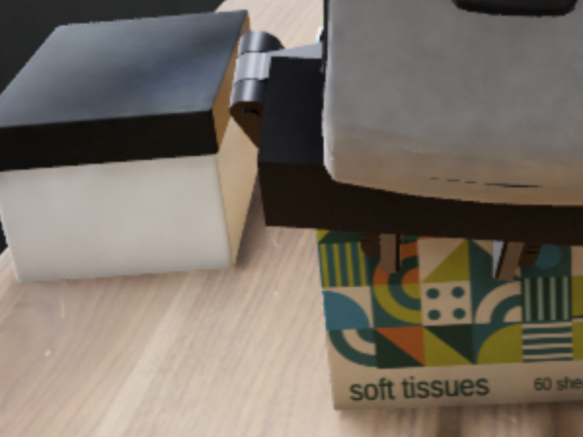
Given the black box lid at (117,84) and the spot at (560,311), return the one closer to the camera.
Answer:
Going with the spot at (560,311).
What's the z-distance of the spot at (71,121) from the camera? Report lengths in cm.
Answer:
I'd say 55 cm.
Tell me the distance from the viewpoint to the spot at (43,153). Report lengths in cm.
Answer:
That's 55 cm.
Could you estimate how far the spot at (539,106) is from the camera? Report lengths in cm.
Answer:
That's 20 cm.
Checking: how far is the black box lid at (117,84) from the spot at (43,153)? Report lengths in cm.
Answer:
They're about 6 cm apart.
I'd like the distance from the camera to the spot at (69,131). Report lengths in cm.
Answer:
Roughly 55 cm.
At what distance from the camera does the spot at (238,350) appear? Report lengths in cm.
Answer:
It's 51 cm away.
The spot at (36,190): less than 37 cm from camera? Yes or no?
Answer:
No.
